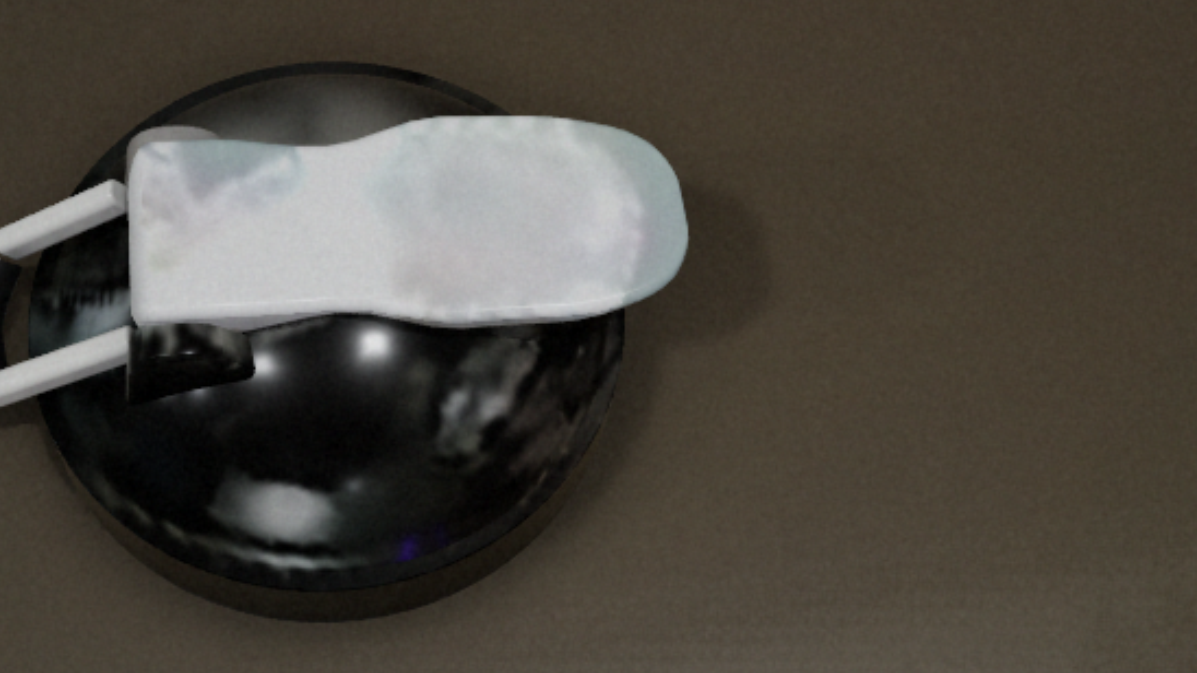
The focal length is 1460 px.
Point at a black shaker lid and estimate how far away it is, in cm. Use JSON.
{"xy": [354, 394], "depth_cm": 21.4}
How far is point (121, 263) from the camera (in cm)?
22.1
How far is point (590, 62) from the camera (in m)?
0.293
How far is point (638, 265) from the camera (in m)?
0.219
